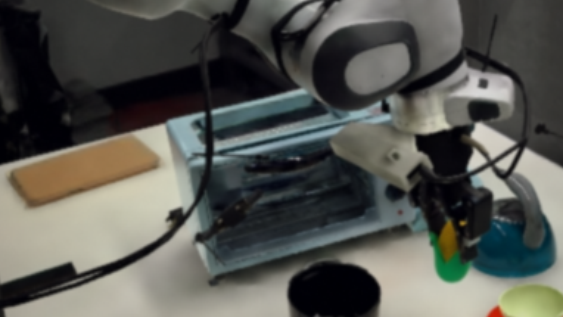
1. What depth would a depth sensor at the camera report for the pale bowl at column 529, row 304?
Close to 3.6 ft.
2. Which is the more distant of the brown cutting board at column 126, row 155 and the teal kettle at column 501, row 252?
the brown cutting board
3. Distance of the black pot at column 316, row 297 from the lens?
The depth is 3.7 ft.
4. Report the depth value at the spot at column 404, row 205.
The spot at column 404, row 205 sits about 4.3 ft away.
5. How far back from the lens is the spot at column 22, row 307?
I'd say 4.3 ft.
6. how much deeper in the frame is the spot at column 379, row 226 than the spot at column 341, row 43
Roughly 1.5 ft farther from the camera.
7. delta depth the spot at column 548, row 106 vs the spot at column 146, row 252?
The spot at column 548, row 106 is farther by 4.4 ft.
8. Checking: how far is the spot at column 347, row 232 from my camera right now?
It's roughly 4.3 ft from the lens.
